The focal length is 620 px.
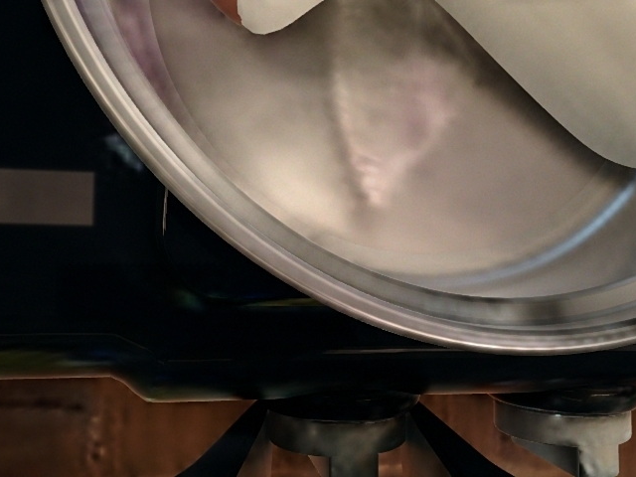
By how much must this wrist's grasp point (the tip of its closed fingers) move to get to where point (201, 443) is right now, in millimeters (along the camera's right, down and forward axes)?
(-29, 11, 16)

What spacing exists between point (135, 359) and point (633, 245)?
7.3 centimetres

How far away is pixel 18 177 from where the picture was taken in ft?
0.30

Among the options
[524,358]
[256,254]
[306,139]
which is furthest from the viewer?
[524,358]

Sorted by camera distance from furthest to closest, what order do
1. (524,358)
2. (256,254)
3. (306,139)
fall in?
(524,358)
(306,139)
(256,254)

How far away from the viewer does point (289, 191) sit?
0.273ft

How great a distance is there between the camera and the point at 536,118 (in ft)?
0.30

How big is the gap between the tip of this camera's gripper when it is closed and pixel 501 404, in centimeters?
3.5

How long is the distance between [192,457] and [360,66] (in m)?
0.10

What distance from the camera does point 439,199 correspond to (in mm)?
88

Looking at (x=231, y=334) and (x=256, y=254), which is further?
(x=231, y=334)

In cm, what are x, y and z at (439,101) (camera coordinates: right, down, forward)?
(1.8, -2.0, 8.9)

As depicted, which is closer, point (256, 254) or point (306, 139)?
point (256, 254)

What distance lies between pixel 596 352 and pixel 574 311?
0.174 feet

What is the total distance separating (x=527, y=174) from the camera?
92 mm

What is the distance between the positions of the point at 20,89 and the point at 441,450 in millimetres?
82

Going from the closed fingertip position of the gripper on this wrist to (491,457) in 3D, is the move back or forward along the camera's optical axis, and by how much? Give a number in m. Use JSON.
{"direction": "forward", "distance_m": 0.028}

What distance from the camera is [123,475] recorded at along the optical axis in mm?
136

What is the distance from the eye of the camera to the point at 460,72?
0.09m

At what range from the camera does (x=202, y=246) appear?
0.308 feet

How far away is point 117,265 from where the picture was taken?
0.09 metres

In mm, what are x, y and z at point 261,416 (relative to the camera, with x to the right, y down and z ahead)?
(-10, 31, 108)

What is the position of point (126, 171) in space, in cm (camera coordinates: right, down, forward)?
(-2.9, -1.0, 9.5)

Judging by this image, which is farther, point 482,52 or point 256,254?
point 482,52

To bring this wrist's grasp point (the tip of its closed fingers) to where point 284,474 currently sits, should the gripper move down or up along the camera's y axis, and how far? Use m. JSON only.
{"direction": "down", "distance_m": 0.019}

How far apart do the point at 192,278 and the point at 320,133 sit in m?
0.03
